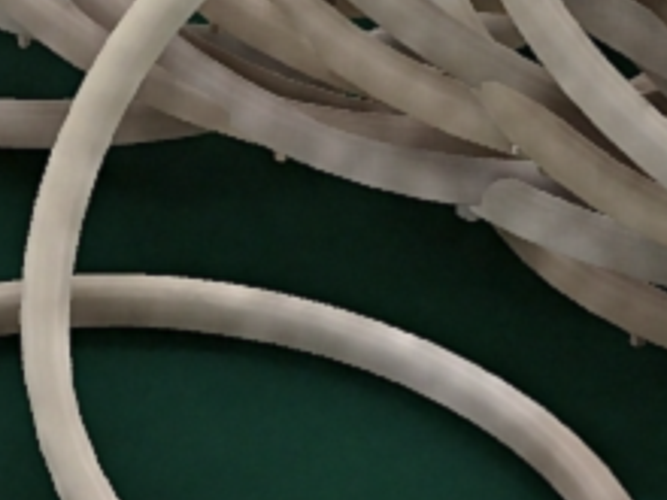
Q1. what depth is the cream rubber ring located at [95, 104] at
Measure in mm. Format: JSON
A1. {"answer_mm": 436}

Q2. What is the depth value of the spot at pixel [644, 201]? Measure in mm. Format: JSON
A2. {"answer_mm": 444}

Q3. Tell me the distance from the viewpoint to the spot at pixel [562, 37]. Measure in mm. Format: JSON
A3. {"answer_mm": 443}

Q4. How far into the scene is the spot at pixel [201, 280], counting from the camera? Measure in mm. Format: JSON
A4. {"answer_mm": 464}

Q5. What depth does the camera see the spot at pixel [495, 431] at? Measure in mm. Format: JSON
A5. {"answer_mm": 448}

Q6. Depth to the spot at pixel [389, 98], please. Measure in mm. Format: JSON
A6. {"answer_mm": 461}

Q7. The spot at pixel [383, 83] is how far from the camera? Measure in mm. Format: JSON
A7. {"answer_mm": 460}

